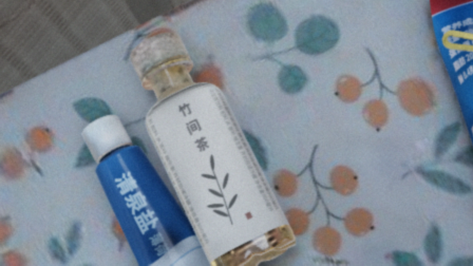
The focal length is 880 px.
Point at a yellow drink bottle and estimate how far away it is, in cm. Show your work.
Position in the image: (239, 190)
Opposite edges: (159, 64), (258, 262)
Size in pixels = sqrt((258 - 159)^2 + (262 - 64)^2) = 221 px
Real size ≈ 16.0 cm
Depth = focal length * real size / size in pixels = 880 * 16.0 / 221 = 63.7 cm
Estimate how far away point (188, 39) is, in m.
0.689
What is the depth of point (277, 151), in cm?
66.3
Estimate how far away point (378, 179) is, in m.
0.653
